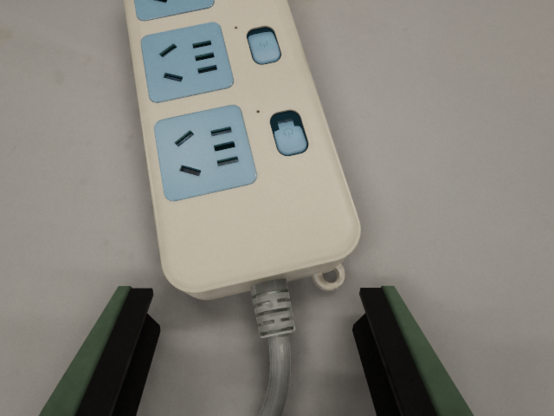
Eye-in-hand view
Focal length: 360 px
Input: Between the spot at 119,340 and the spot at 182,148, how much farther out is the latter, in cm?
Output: 2.8
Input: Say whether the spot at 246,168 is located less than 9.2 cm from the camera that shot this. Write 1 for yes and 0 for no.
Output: 0
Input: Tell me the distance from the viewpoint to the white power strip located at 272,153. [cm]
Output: 13.2
